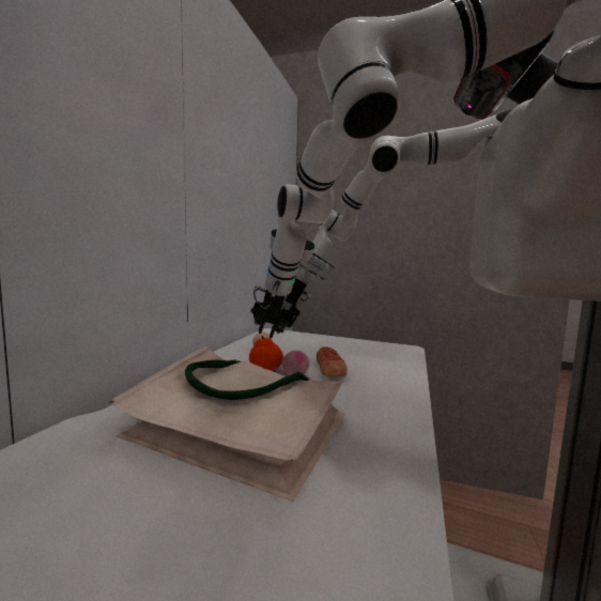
What depth would a depth sensor at the camera report for point 295,437? Write numbers in words.
Four hundred thirty-three millimetres
which is nearer, the orange striped bread at 328,358 or the beige handbag at 282,418
The beige handbag
camera to the pink round toy at 296,363 distance pls
Write numbers in words.
Seven hundred sixty millimetres
I want to know how far point 93,451 is from the camera. Write numbers in words.
Four hundred fifty-nine millimetres
what is distance of point 111,131 to the camera
Write numbers in words.
Five hundred ninety millimetres
Tell me how far it is between the beige handbag at 282,418 and the orange striped bread at 328,358. Write numbers in words.
Three hundred thirty-eight millimetres
Need the closer of point 245,265 and point 548,295 to the camera.
Point 548,295
Point 430,327 and point 142,583: which of them is farther from the lens?
Point 430,327
